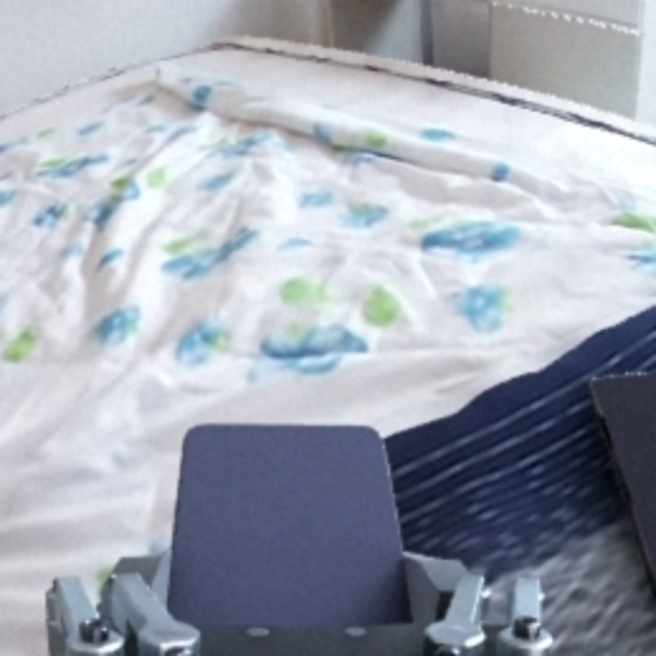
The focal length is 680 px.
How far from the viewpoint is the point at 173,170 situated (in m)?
0.835

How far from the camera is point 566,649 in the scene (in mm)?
306

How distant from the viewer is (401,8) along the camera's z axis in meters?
1.730

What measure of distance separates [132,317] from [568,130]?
0.628 meters

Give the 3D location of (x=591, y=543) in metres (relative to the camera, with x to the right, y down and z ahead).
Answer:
(0.153, 0.120, 0.358)

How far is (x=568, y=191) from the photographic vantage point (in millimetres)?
714

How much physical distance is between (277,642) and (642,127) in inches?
38.69

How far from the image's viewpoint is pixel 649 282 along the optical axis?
562 mm

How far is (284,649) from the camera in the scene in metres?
0.119

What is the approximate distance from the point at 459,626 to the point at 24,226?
0.797 m

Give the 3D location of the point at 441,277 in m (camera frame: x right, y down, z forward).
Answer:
(0.102, -0.046, 0.606)

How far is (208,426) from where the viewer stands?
0.819 ft

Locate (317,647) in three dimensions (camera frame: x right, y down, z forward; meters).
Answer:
(-0.001, 0.061, 0.121)

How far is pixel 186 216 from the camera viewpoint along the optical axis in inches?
28.76

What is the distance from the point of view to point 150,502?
0.431 metres
